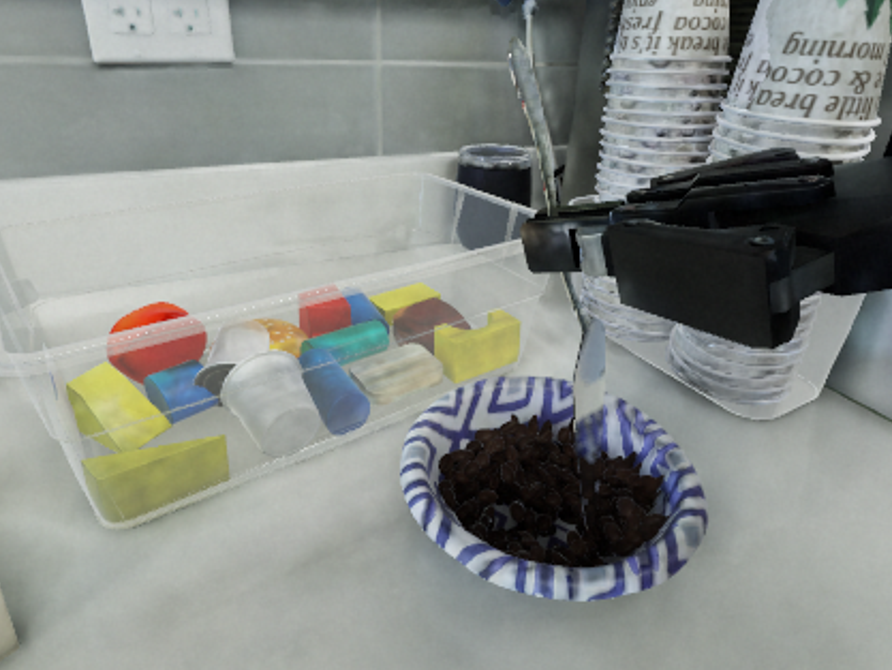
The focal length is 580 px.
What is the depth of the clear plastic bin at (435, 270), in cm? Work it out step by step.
Real size ≈ 29.0 cm
Edges: (21, 382), (534, 312)
Size in the image = √((534 - 21)² + (382 - 312)²) = 518 px
Depth = focal length × real size / size in the image = 580 × 29.0 / 518 = 32.5 cm
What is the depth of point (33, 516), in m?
0.296
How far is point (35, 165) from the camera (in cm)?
50.6
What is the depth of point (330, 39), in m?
0.579
